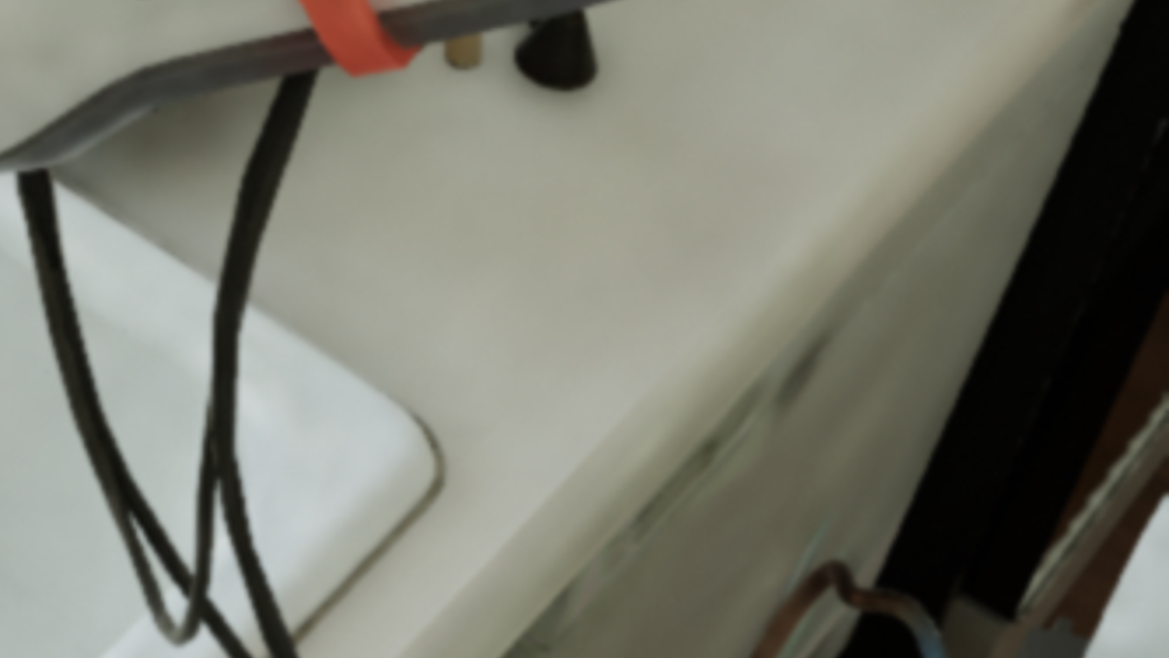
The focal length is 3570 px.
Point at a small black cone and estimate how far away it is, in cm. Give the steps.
Pixel: (565, 54)
Opposite edges: (518, 64), (594, 45)
Span in pixels = sqrt((594 - 518)^2 + (64 - 45)^2) = 78 px
True span ≈ 3.3 cm
Distance from the camera = focal length * true span / span in pixels = 3570 * 3.3 / 78 = 151.0 cm
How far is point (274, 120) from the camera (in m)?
0.86
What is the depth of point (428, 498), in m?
1.34
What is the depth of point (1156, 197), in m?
2.05
